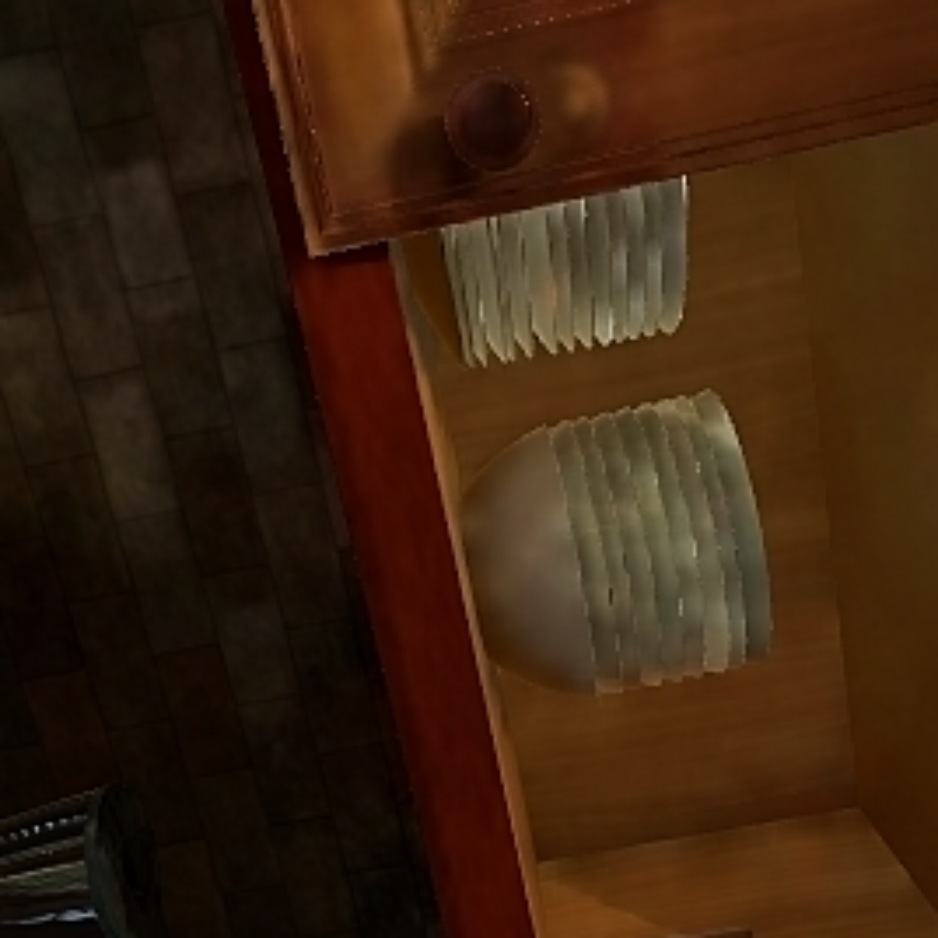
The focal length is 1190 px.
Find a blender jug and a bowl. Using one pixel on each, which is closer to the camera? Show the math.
Blender jug: at (57, 908), depth ≈ 70.9 cm
Bowl: at (530, 502), depth ≈ 60.9 cm
Depths: 60.9 < 70.9
Answer: bowl
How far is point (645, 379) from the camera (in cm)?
79.6
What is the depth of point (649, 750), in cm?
87.9
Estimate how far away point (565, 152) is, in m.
0.40
